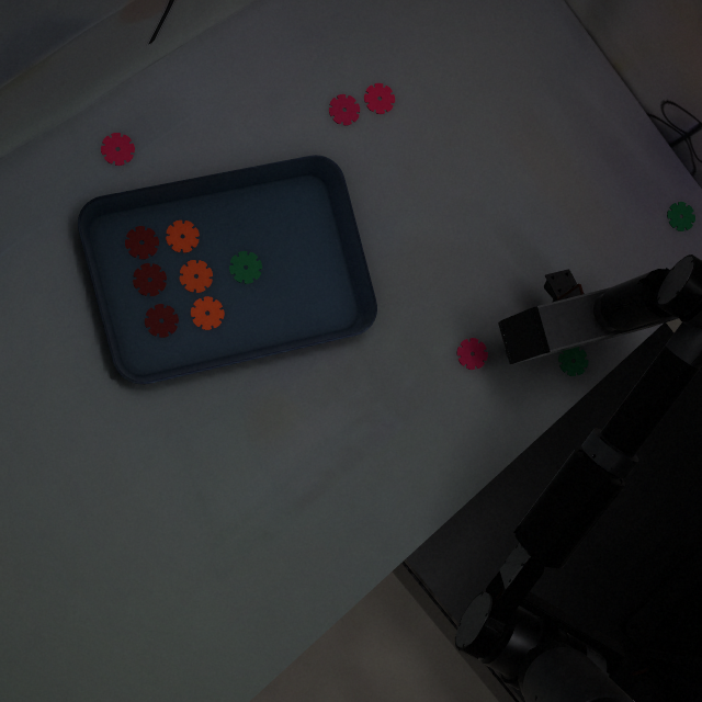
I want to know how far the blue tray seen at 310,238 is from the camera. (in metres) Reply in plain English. Its depth is about 1.31 meters.
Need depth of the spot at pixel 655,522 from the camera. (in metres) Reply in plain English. That's 1.75 meters.
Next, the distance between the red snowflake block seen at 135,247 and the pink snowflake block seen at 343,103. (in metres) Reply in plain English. Around 0.27 meters.
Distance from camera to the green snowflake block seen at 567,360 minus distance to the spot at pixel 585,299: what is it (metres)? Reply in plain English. Around 0.18 meters deeper.
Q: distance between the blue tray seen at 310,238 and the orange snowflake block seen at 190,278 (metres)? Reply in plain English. Around 0.13 meters, point to point.
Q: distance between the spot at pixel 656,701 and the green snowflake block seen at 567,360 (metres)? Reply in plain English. It's about 0.61 meters.
